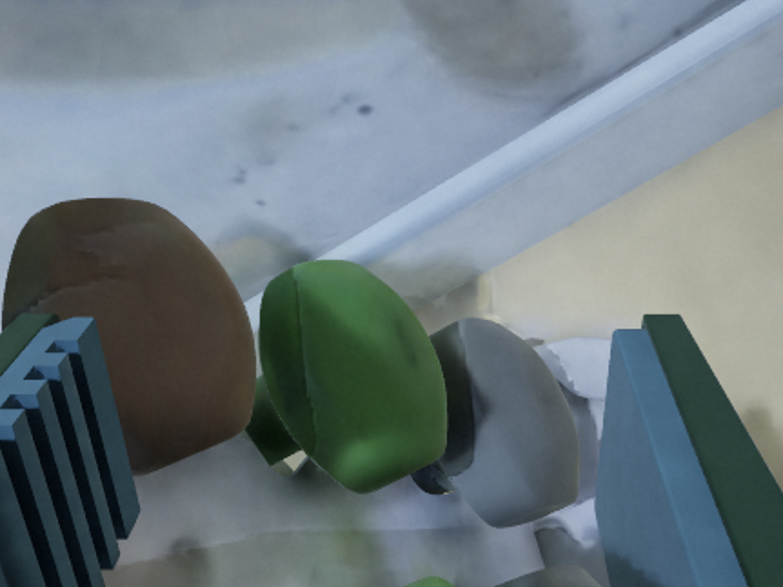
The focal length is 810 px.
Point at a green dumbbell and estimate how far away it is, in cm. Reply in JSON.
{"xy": [329, 380], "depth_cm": 24.6}
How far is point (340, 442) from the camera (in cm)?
25.1
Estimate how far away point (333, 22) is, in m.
0.322
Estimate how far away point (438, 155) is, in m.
0.410
